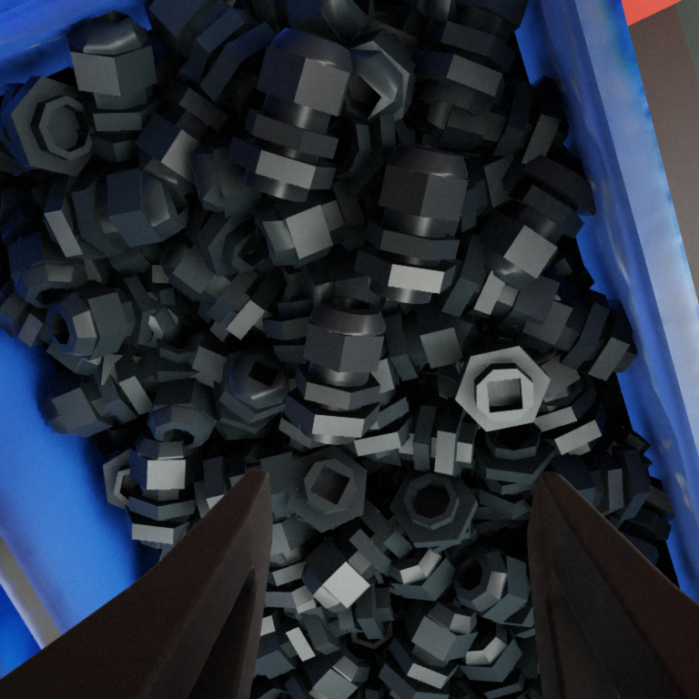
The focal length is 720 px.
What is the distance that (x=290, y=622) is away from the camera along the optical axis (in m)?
0.22

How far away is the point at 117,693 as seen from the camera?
61mm

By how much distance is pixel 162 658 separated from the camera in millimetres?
66

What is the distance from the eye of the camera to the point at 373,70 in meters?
0.15

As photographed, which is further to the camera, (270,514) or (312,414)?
(312,414)

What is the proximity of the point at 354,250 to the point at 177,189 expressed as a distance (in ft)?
0.15

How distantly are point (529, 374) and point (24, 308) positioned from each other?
0.447 feet

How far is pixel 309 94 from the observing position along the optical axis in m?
0.15

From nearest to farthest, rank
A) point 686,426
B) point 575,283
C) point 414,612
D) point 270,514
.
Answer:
1. point 270,514
2. point 686,426
3. point 575,283
4. point 414,612

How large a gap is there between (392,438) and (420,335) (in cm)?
2.9

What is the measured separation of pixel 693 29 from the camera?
0.28 meters

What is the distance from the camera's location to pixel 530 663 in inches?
8.57

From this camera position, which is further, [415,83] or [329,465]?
[329,465]

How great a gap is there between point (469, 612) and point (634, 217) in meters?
0.12

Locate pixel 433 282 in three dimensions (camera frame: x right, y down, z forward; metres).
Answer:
(0.019, -0.015, 0.160)

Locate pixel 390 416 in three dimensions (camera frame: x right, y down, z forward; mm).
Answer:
(11, 18, 193)

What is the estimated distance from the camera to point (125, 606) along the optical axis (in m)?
0.07
